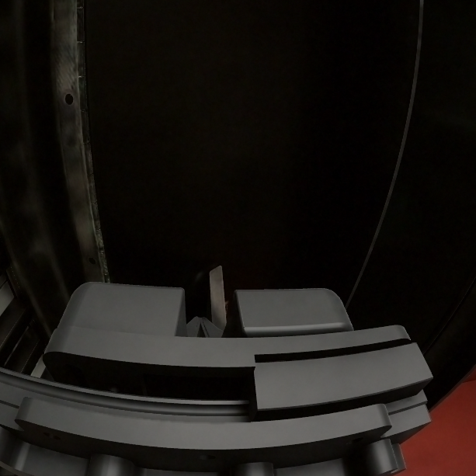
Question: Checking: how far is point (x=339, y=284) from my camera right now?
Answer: Point (x=339, y=284) has a depth from the camera of 221 mm.

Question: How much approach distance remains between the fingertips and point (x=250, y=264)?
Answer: In the gripper's forward direction, the gap from the tips to point (x=250, y=264) measures 42 mm.

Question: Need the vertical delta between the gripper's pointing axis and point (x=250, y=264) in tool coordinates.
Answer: The up/down move of the end effector in its own frame that lines it up with point (x=250, y=264) is 7 mm up.

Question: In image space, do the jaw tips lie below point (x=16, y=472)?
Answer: No.

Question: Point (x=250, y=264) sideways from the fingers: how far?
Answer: The left-right offset of point (x=250, y=264) with respect to the end effector is 32 mm right.

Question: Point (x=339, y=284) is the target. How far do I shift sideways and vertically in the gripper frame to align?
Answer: Aligning the claw with point (x=339, y=284) in the gripper's frame takes 114 mm right and 32 mm down.

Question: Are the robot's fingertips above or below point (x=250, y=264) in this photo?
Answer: In the photo, the robot's fingertips are below point (x=250, y=264).

